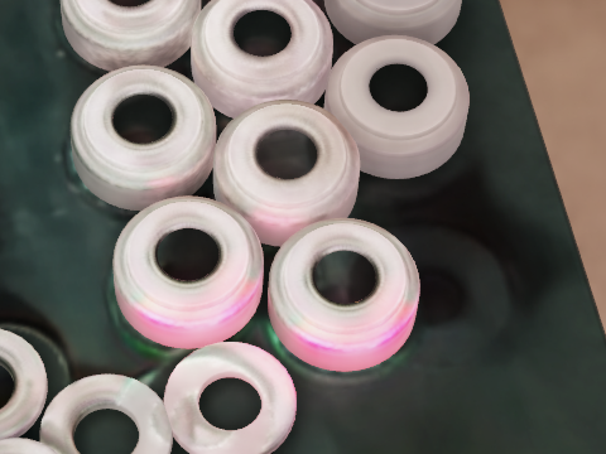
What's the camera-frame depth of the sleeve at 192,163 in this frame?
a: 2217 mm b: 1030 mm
b
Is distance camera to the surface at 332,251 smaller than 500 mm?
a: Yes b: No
b
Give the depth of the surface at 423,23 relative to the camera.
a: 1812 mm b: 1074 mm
b
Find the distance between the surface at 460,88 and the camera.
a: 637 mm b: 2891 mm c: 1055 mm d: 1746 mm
c
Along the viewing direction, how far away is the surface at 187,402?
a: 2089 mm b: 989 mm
b
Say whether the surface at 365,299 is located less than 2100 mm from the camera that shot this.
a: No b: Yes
b
